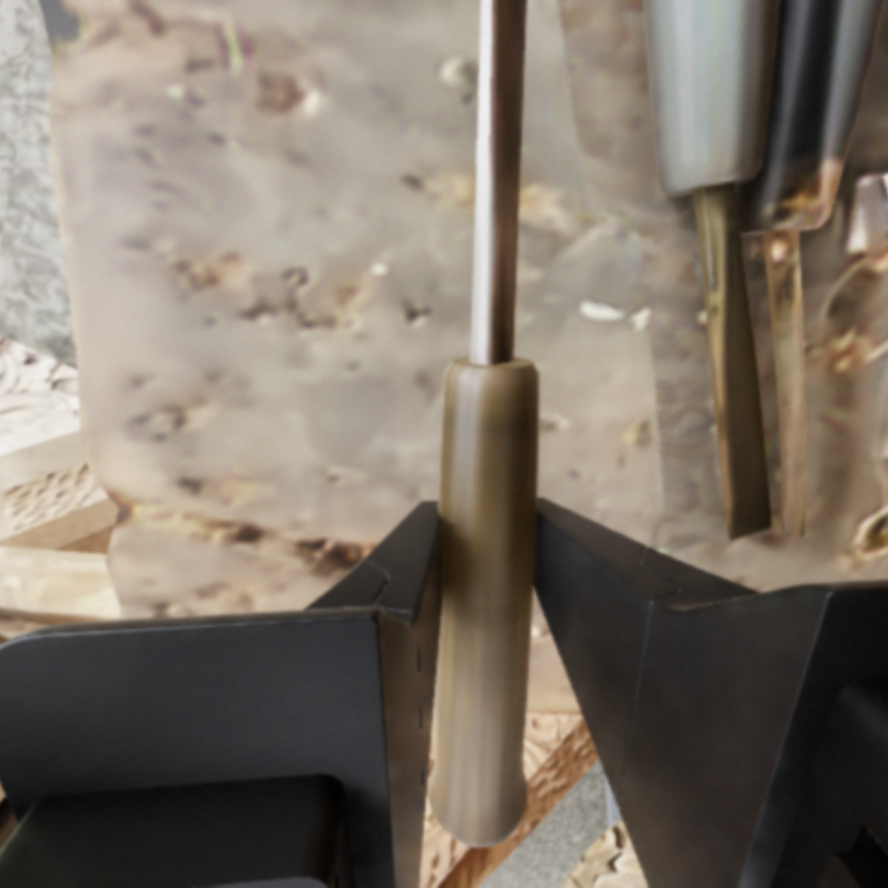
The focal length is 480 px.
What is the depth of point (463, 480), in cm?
8.8
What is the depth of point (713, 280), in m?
0.117
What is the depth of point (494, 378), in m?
0.082
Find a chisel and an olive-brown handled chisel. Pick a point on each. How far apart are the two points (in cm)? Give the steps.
Chisel: at (720, 137), depth ≈ 10.2 cm
Olive-brown handled chisel: at (494, 781), depth ≈ 11.1 cm
Offset in the image plane ≈ 15.2 cm
Depth offset = 11.1 − 10.2 = 0.9 cm
Total distance = √(offset in the image plane² + depth offset²) = √(15.2² + 0.9²) = 15.2 cm
